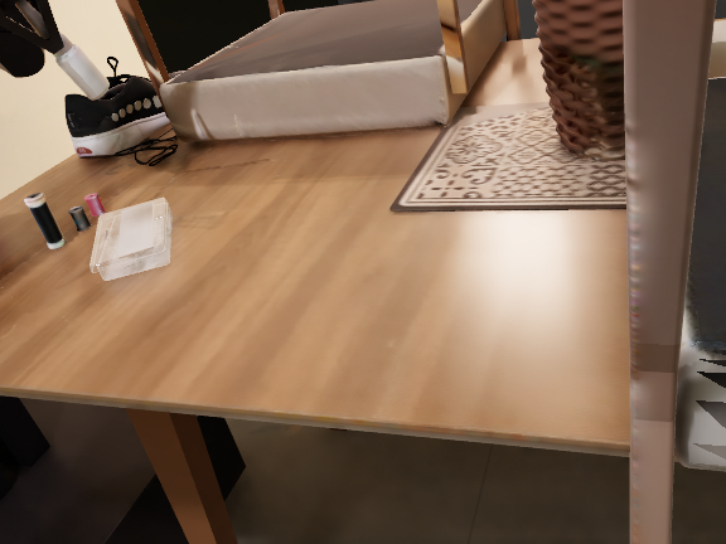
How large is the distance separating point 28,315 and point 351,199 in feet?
1.11

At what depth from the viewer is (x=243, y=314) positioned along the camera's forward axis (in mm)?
582

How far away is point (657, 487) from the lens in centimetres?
32.7

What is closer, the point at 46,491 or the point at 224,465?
the point at 46,491

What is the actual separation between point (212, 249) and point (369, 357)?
0.897 ft

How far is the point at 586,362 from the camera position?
1.440 feet

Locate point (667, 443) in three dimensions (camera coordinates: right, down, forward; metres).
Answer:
(0.147, 0.083, 0.314)

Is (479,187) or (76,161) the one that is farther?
(76,161)

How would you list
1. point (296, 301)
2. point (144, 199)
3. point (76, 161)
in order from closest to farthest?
point (296, 301) → point (144, 199) → point (76, 161)

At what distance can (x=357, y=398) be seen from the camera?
0.46m

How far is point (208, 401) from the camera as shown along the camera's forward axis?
492 millimetres

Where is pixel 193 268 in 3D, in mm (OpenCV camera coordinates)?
(-167, -3, 672)

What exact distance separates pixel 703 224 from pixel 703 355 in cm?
11.7

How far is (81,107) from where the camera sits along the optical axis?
99.4cm

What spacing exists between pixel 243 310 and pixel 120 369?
108 mm

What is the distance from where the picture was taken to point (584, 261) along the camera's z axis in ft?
1.77

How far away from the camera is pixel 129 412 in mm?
889
